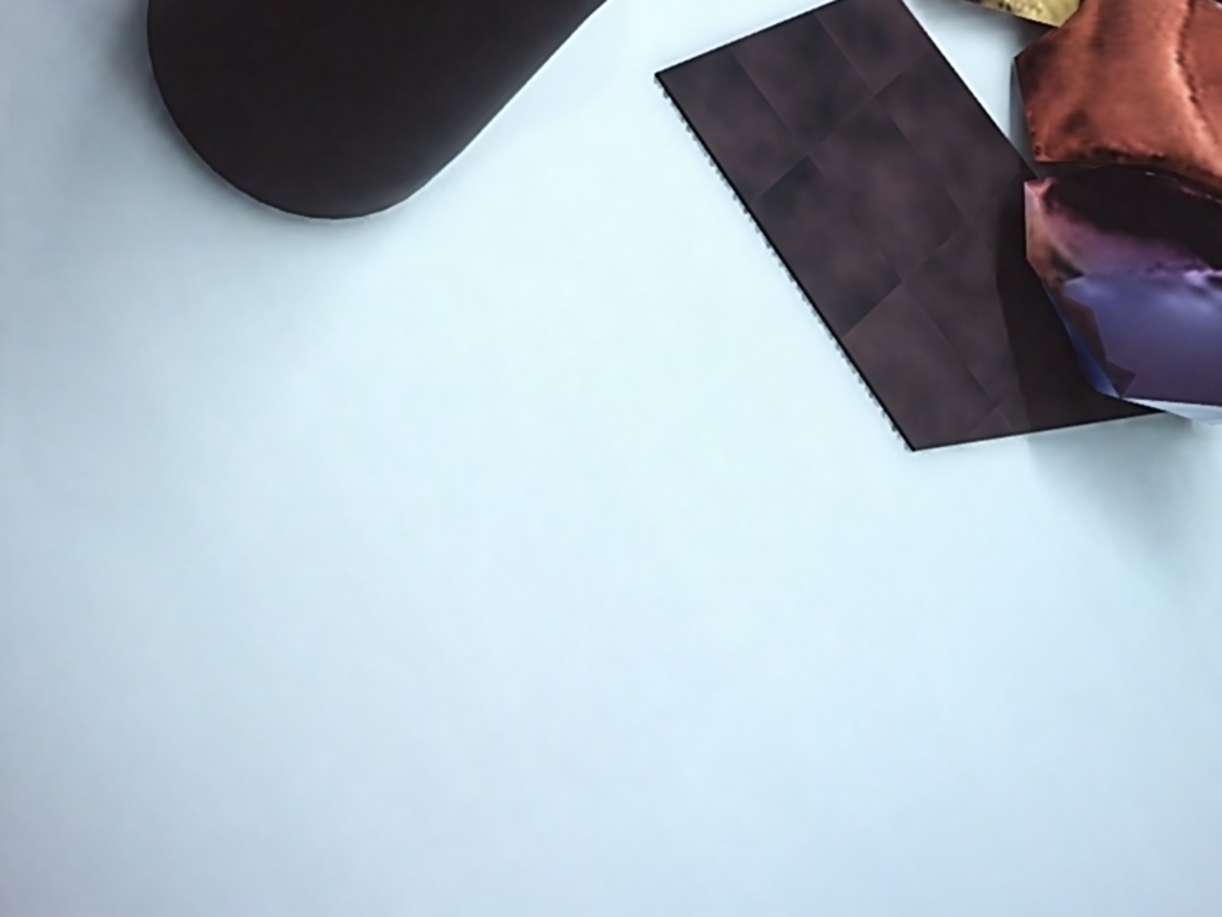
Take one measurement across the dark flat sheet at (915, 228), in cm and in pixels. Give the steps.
Real size ~ 13.8 cm
Endpoints: (775, 24), (1053, 429)
Apparent size = sqrt((1053 - 775)**2 + (429 - 24)**2) = 491 px
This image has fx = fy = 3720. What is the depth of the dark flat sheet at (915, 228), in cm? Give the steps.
Distance from the camera = focal length * real size / apparent size = 3720 * 13.8 / 491 = 104.6 cm
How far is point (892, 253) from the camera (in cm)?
103.4
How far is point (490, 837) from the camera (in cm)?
92.8
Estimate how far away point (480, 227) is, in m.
0.971
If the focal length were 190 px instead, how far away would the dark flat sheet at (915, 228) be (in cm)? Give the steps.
Distance from the camera = focal length * real size / apparent size = 190 * 13.8 / 491 = 5.3 cm
